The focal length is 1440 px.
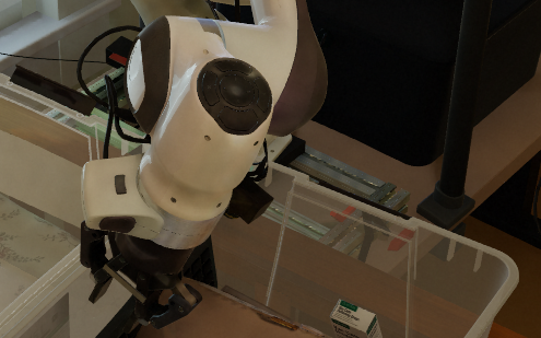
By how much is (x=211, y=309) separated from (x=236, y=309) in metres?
0.03

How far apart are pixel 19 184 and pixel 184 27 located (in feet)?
1.85

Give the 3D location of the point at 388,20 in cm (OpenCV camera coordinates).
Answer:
(16.6, -20.9, 203.9)

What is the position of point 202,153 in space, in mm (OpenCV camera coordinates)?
(-57, -13, 1202)

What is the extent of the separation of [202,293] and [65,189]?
258mm

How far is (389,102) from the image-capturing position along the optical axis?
80.64 inches

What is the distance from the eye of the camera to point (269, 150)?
1998 mm

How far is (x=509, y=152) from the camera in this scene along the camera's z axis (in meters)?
2.12

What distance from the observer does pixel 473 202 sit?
2006 mm

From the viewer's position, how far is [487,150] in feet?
6.95

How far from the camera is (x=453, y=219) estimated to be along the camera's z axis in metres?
1.98

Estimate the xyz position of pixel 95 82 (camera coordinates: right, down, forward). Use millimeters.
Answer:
(-271, -134, 2219)

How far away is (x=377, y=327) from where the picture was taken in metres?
1.54

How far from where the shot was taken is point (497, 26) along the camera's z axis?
2.04m

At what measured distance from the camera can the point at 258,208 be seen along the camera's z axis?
1364mm

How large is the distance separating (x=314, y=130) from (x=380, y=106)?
12.5 cm

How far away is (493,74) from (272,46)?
893mm
